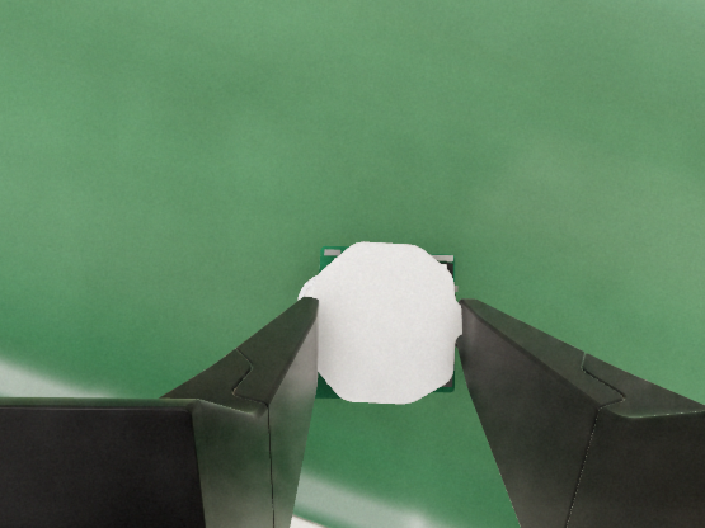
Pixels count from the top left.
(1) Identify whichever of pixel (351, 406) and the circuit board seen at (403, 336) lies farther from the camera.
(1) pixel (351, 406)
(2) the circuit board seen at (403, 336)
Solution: (1) pixel (351, 406)
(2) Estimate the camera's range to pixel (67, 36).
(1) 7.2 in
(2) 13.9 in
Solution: (1) 7.2 in
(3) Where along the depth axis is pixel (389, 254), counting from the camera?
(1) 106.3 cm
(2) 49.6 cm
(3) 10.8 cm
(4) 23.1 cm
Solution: (3) 10.8 cm
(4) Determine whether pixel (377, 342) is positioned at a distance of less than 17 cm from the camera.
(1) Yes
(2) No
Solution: (1) Yes
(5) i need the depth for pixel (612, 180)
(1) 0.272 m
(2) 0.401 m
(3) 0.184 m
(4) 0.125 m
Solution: (3) 0.184 m
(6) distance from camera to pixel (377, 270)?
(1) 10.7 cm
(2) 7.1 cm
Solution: (1) 10.7 cm
